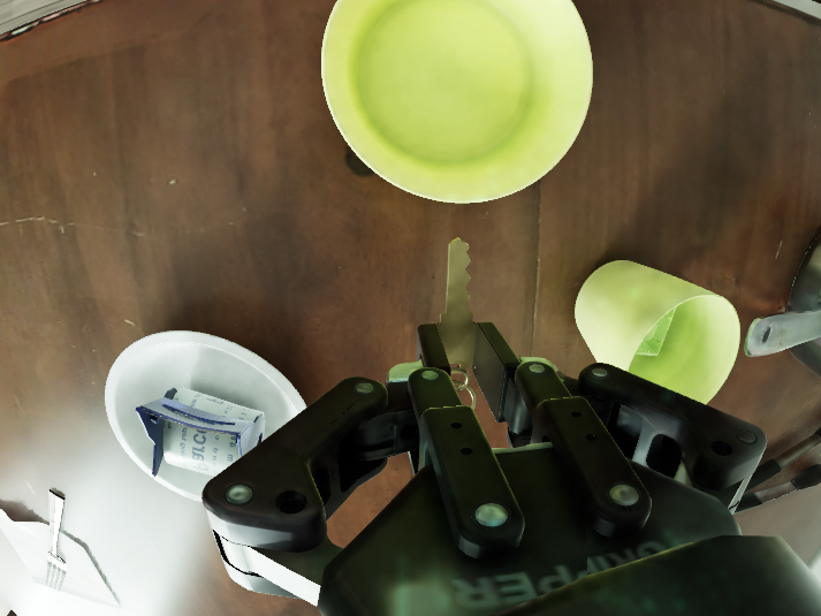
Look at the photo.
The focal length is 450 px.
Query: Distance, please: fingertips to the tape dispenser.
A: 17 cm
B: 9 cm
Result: A
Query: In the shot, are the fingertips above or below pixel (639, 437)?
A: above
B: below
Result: A
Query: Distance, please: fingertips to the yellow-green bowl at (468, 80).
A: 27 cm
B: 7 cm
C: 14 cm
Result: C
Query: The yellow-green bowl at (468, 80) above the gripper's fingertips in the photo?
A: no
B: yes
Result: B
